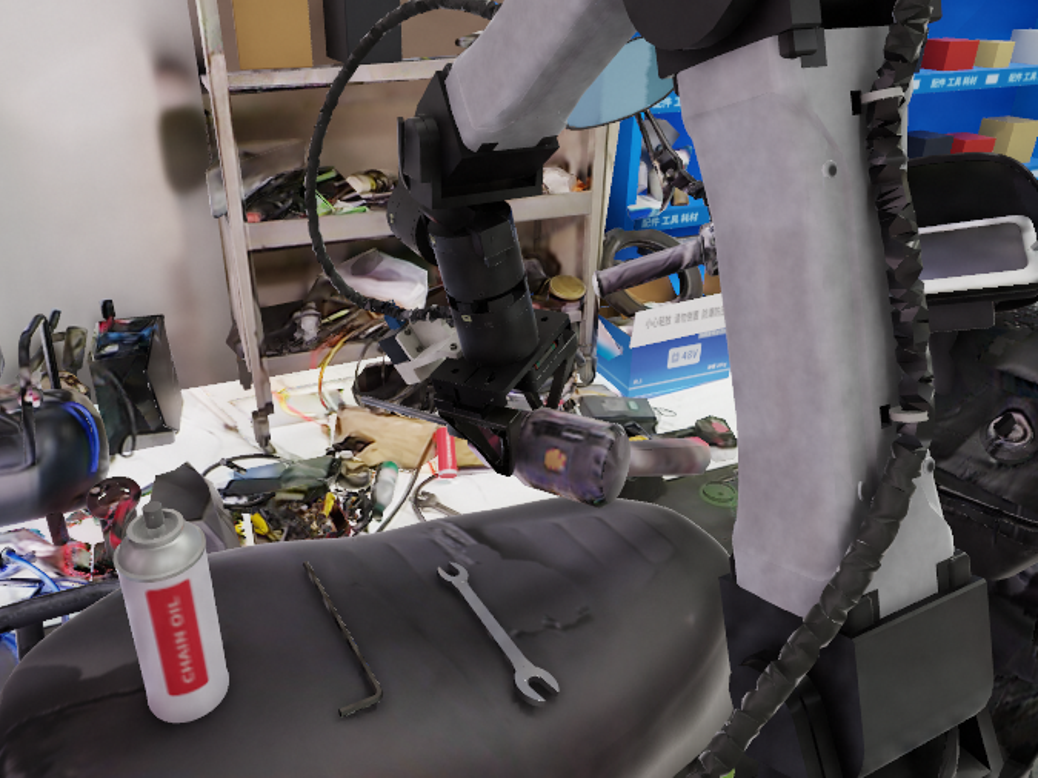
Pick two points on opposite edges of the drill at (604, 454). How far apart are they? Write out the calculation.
Real size: about 6.2 cm
Edge pixels: (594, 507), (610, 423)
Apparent size = sqrt((610 - 594)^2 + (507 - 423)^2) = 86 px
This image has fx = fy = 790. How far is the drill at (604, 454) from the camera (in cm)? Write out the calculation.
Distance from the camera = focal length * real size / apparent size = 790 * 6.2 / 86 = 57.0 cm
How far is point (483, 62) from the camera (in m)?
0.426
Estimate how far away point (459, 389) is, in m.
0.552
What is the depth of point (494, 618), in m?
0.640
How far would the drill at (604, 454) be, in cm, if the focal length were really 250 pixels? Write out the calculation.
Distance from the camera = focal length * real size / apparent size = 250 * 6.2 / 86 = 18.0 cm
